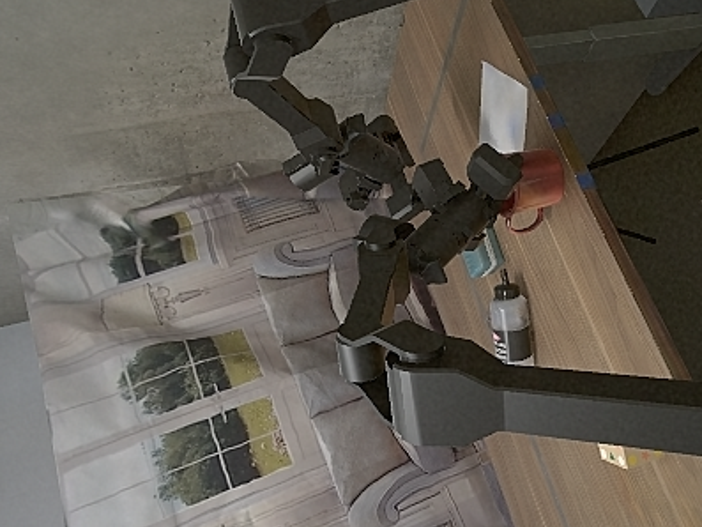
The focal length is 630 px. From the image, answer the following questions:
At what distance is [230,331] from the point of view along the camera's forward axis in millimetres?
1481

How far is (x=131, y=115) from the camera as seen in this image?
1.420 meters

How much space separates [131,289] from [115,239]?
0.434 feet

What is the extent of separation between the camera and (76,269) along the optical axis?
59.44 inches

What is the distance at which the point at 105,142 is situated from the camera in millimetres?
1478

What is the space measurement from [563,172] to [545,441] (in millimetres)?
500

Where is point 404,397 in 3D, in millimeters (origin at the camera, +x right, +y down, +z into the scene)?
(40, 98, 463)

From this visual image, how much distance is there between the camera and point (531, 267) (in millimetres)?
988

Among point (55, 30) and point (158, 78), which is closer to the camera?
point (55, 30)

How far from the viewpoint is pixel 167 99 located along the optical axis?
140.2 cm

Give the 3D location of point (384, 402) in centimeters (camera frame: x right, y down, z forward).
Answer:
(3.0, 11.7, 53.0)

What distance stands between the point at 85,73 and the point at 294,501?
37.28 inches

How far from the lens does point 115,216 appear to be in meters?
1.572

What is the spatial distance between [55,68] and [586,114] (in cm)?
145.4

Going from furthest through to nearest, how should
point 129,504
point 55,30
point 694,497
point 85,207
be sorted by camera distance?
point 85,207 > point 129,504 > point 55,30 > point 694,497

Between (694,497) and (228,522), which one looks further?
(228,522)

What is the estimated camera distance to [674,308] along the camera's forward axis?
193.7 centimetres
